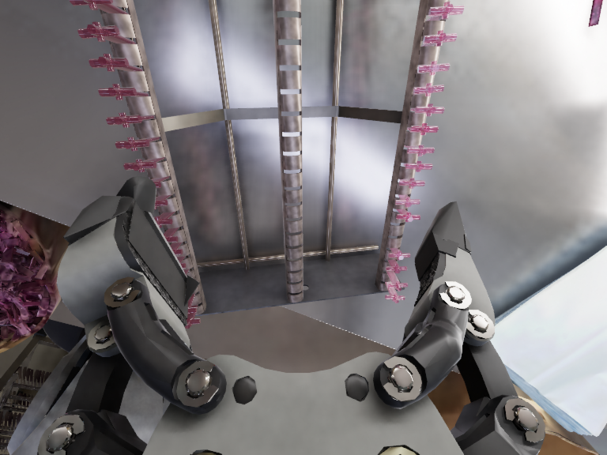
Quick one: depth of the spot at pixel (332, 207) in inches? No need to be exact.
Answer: roughly 11 inches
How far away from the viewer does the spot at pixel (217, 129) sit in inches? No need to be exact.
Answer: roughly 9 inches
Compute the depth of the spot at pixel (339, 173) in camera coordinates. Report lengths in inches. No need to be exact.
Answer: roughly 10 inches
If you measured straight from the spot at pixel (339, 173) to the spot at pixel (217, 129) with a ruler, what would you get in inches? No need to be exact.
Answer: roughly 4 inches
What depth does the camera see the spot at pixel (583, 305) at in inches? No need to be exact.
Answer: roughly 16 inches
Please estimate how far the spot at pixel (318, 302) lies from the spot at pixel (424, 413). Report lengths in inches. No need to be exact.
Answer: roughly 11 inches
